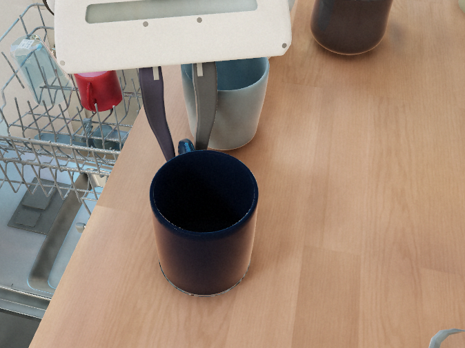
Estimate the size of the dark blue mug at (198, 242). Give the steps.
True span: about 12.2 cm
Opposite edges: (193, 294), (208, 150)
Span in the image = sqrt((208 - 193)^2 + (294 - 150)^2) = 145 px
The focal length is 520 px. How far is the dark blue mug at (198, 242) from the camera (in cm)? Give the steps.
Distance = focal length * true span / span in the image = 520 * 12.2 / 145 = 43.8 cm
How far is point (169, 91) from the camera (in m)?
0.620
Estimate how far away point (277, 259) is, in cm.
46.6
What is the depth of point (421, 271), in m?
0.459
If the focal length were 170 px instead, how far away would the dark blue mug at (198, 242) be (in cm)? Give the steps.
Distance = focal length * true span / span in the image = 170 * 12.2 / 145 = 14.3 cm
